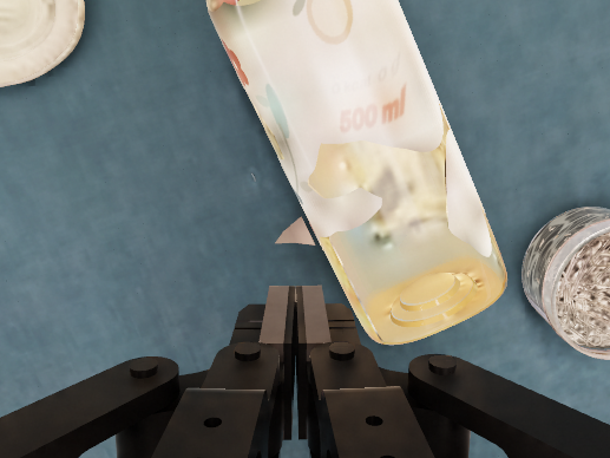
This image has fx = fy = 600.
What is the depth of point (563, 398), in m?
0.294
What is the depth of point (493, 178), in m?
0.265
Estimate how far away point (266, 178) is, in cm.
26.0
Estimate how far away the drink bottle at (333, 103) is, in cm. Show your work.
True span ≈ 5.7 cm
Edge pixels: (266, 133), (424, 65)
Span in the image = sqrt((424 - 266)^2 + (133 - 65)^2) = 172 px
Depth = focal length * true span / span in the image = 600 * 5.7 / 172 = 19.9 cm
